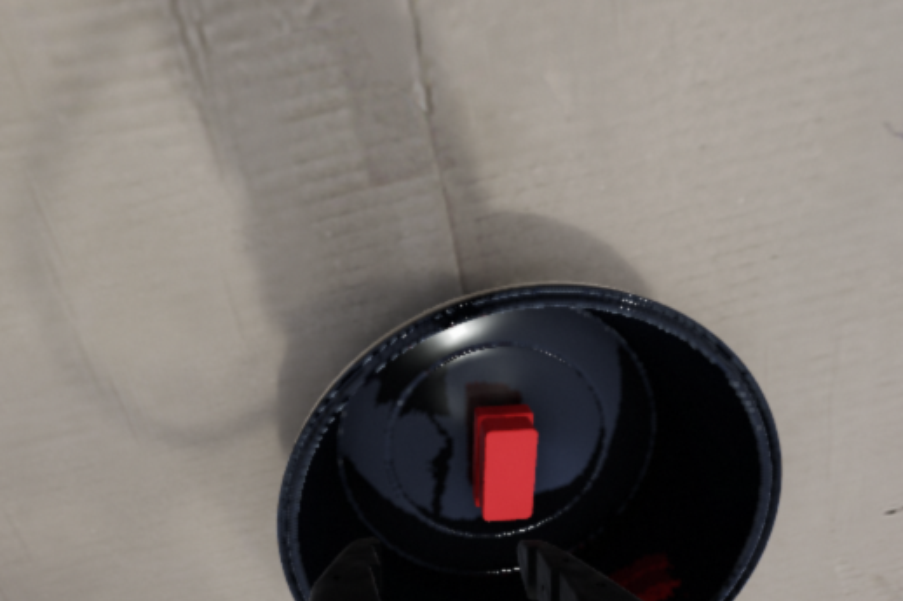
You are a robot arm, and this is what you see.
Input: how wide would u say the red block is
In cm, please.
Output: 2.1 centimeters
Input: How long is it, the red block in cm?
Output: 4.0 centimeters
Input: camera to the red block distance pls
In cm, please.
Output: 15.3 centimeters
